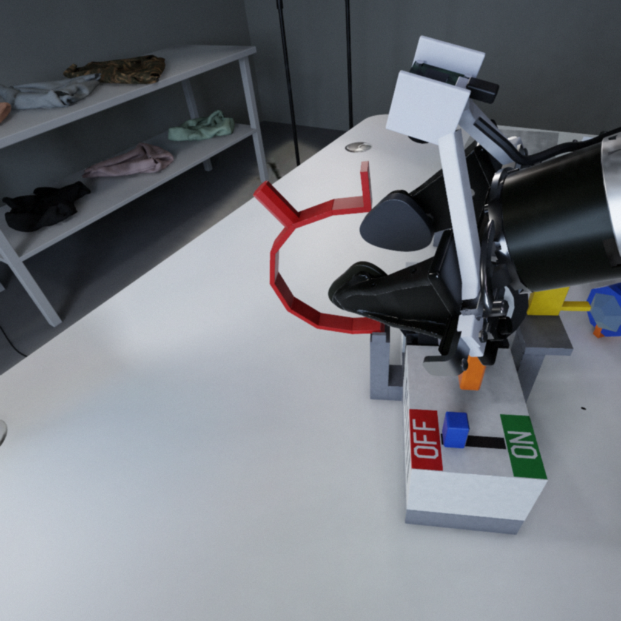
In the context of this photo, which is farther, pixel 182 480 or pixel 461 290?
pixel 182 480

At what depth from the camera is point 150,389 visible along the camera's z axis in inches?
21.13

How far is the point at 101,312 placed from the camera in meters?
0.663

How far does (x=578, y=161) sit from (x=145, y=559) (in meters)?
0.443

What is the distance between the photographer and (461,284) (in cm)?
17.9

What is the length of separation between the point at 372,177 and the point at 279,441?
65.8cm

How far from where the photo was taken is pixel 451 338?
6.87 inches

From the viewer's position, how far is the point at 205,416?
49.7cm

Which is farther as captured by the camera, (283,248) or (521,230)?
(283,248)

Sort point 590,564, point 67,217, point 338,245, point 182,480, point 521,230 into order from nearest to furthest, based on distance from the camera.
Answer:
point 521,230 → point 590,564 → point 182,480 → point 338,245 → point 67,217

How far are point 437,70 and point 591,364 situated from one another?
0.460 m

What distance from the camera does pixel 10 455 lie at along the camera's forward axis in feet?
1.584

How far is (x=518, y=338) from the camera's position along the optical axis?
0.428 meters

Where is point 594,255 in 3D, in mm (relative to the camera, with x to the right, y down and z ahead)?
(110, -21, 164)

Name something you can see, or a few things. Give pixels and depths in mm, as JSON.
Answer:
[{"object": "grey toy machine", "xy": [486, 478], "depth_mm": 314}, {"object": "brown camouflage garment", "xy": [137, 77], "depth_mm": 1819}]

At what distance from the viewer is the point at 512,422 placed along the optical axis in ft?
1.122

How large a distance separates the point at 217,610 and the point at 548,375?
421mm

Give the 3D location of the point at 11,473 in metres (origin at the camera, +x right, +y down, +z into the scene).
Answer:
(-0.329, 0.180, 0.465)
